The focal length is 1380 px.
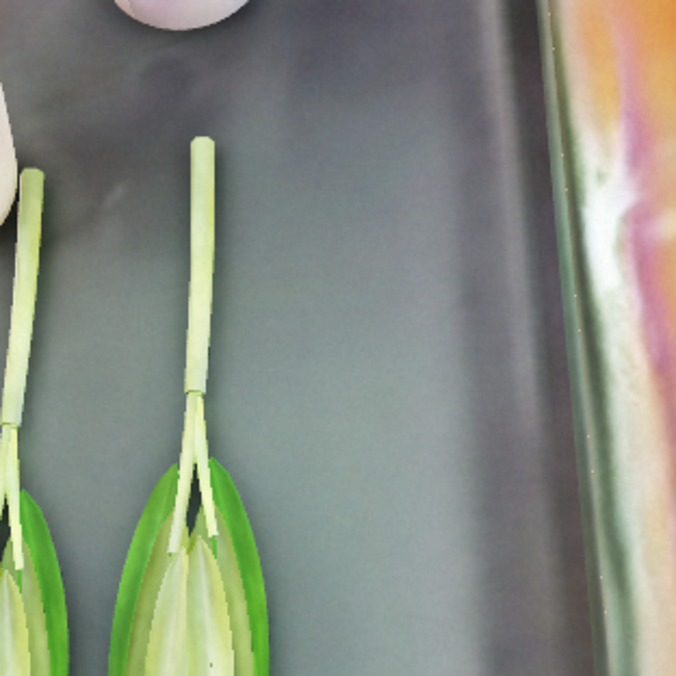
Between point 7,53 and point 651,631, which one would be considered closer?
point 651,631

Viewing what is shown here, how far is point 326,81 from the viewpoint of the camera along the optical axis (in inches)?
18.80

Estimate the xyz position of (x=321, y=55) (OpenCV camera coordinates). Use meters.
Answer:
(-0.006, -0.099, 0.482)

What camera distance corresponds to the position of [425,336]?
0.44 metres

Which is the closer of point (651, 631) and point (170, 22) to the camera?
point (651, 631)

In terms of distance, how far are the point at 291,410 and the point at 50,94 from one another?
0.479ft

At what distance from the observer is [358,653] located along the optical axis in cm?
40.4

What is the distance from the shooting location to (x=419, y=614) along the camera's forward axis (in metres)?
0.41

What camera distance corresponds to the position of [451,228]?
0.46 m

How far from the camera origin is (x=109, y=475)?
0.42 meters

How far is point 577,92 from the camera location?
0.47 meters

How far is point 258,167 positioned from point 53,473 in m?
0.12

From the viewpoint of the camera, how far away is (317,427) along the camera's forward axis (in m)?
0.43

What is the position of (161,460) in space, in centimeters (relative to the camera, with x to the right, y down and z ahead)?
(-5.5, 3.8, 42.7)

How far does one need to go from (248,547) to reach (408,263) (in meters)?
0.11

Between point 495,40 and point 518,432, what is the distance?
142mm

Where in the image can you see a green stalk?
[198, 321]
